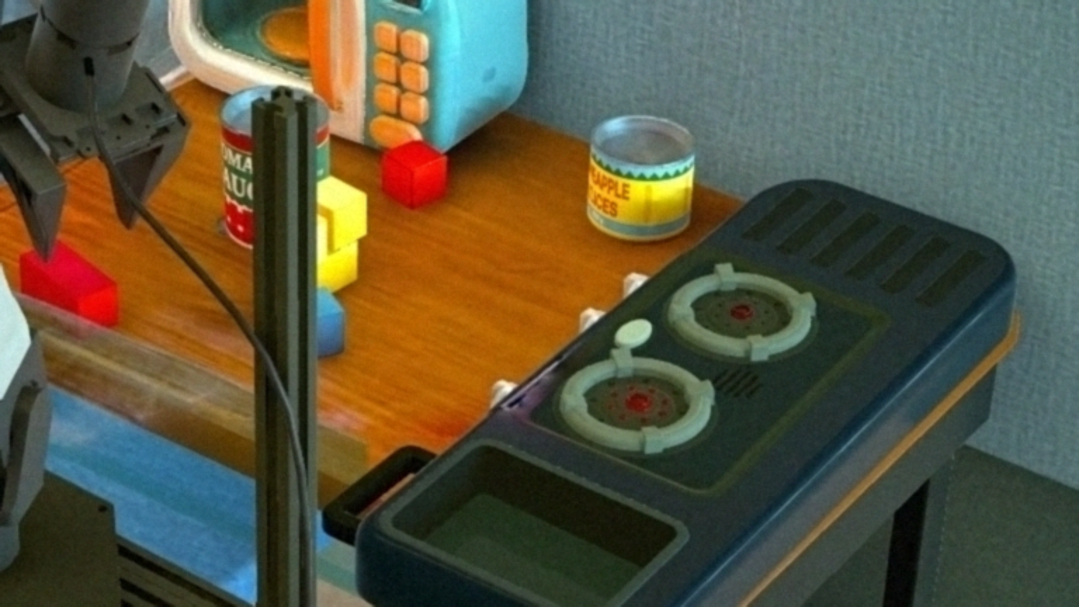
how far is it the red block located at (422, 174) to the toy stove located at (752, 447)
[metres] No need to be exact. Answer in JSON.
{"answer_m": 0.4}
farther from camera: the toy stove located at (752, 447) or the red block located at (422, 174)? Answer in JSON.
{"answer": "red block"}
Before the grasp: does the red block located at (422, 174) fit within a 0.07 meters grip aperture? Answer in JSON.
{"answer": true}
